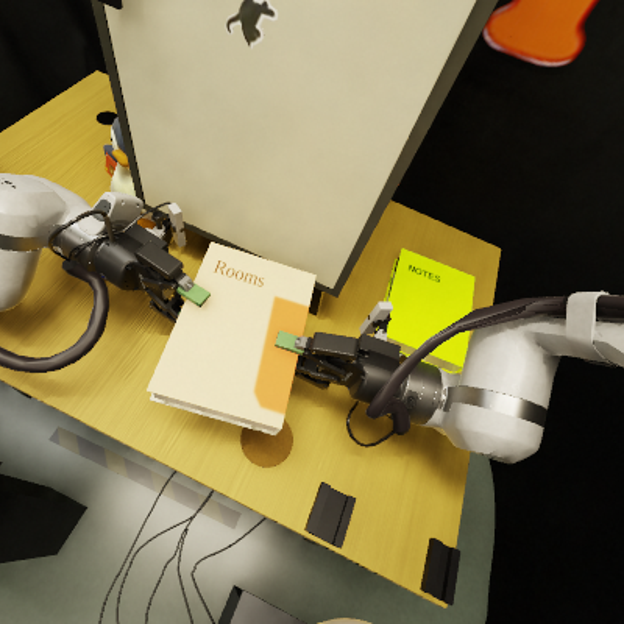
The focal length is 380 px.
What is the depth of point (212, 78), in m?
0.435
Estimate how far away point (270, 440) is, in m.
0.632
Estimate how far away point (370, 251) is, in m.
0.889
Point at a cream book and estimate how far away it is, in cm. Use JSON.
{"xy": [234, 386], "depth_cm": 46.9}
